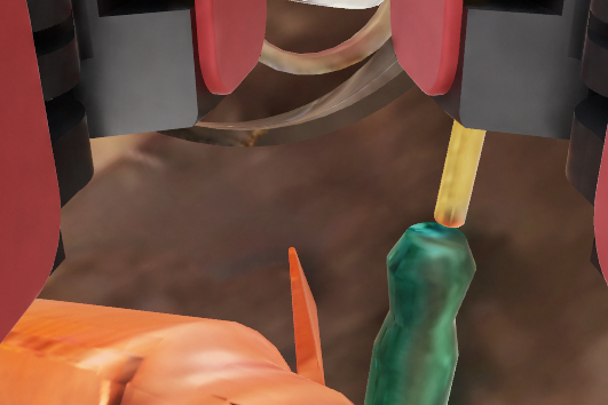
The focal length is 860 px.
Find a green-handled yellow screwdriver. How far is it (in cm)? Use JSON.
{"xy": [410, 403], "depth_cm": 24.1}
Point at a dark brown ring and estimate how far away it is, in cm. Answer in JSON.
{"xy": [380, 69], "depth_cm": 20.5}
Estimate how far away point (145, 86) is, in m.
0.124
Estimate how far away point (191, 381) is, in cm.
17.3
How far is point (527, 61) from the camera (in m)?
0.119
